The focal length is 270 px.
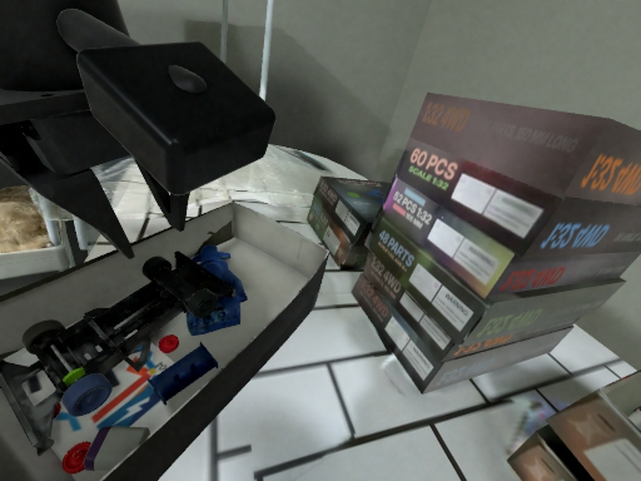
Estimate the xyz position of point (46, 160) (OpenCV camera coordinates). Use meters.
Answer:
(-0.112, -0.033, 0.111)

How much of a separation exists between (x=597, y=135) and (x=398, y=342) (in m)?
0.213

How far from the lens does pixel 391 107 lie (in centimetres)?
106.2

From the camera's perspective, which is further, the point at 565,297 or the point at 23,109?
the point at 565,297

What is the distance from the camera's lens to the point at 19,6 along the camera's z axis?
0.302ft

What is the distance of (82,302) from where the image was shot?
214mm

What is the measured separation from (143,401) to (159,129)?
0.188 metres

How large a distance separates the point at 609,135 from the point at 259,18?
84.7 centimetres

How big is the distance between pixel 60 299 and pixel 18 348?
3.9cm

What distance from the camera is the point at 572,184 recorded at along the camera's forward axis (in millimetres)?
149

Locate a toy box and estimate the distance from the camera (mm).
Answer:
(349, 262), 375 mm

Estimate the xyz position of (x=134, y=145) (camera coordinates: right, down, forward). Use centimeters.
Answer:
(-5.5, -2.8, 8.0)

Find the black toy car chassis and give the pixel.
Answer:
(92, 332)

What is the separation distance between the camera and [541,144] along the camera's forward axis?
16.0 centimetres

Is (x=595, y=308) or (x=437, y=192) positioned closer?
(x=437, y=192)

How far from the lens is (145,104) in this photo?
0.072 metres

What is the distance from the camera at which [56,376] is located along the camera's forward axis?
0.539ft

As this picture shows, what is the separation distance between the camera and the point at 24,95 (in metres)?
0.102

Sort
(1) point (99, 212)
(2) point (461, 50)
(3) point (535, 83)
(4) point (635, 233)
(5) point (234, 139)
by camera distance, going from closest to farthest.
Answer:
1. (5) point (234, 139)
2. (1) point (99, 212)
3. (4) point (635, 233)
4. (3) point (535, 83)
5. (2) point (461, 50)
